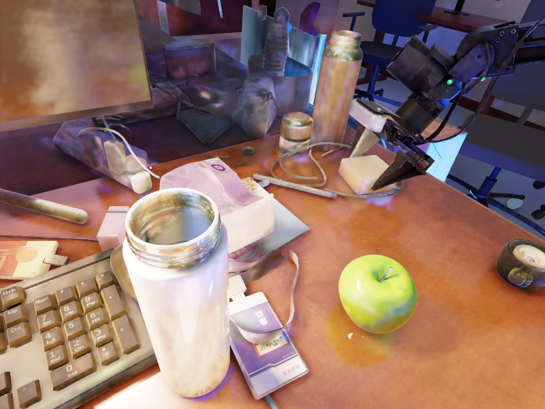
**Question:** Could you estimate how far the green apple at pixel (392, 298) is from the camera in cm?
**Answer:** 30.8 cm.

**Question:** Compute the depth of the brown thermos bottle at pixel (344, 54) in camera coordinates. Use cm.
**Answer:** 54.5 cm.

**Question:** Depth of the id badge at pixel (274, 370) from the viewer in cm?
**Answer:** 30.9 cm.

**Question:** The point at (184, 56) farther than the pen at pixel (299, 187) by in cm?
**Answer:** 35.1 cm.

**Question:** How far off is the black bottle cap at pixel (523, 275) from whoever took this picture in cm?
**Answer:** 39.0 cm.

